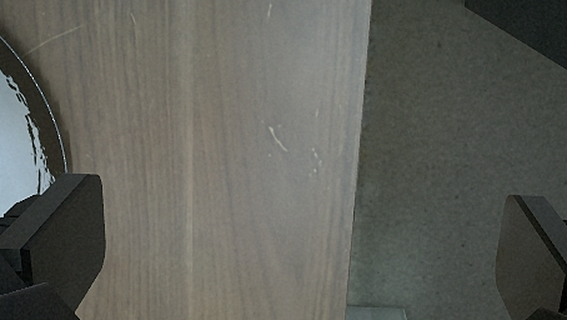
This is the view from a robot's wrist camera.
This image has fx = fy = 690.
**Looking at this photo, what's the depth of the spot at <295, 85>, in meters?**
0.441 meters

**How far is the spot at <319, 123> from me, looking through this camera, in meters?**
0.449 meters

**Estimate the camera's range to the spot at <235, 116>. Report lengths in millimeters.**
450 millimeters

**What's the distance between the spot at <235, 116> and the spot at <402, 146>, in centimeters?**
94.5 centimeters

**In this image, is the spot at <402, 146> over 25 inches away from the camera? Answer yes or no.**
yes

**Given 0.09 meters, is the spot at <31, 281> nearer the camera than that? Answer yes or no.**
no

